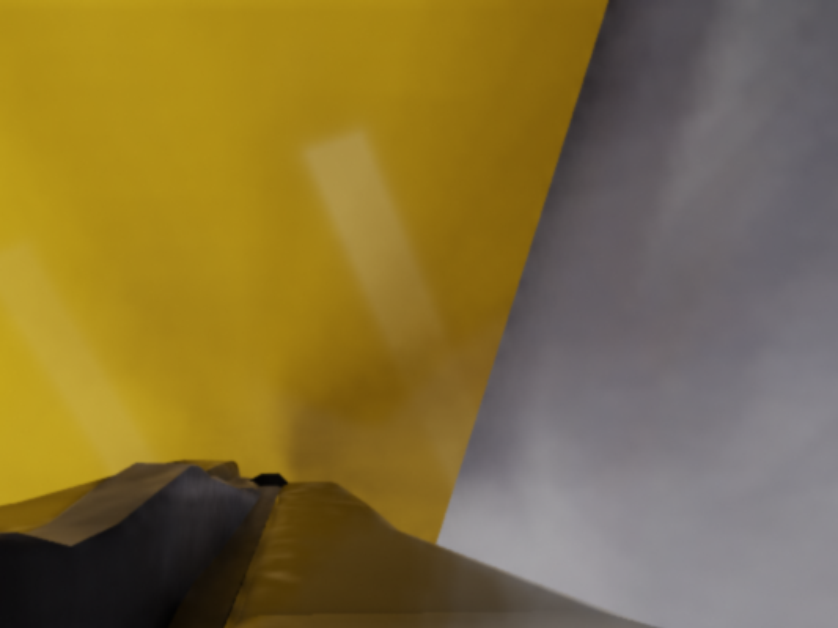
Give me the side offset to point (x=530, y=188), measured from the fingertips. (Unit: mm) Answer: 22 mm right
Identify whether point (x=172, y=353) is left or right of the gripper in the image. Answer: Left
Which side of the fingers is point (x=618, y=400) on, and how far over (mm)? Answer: 40 mm right
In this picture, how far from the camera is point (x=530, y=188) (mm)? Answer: 84 mm
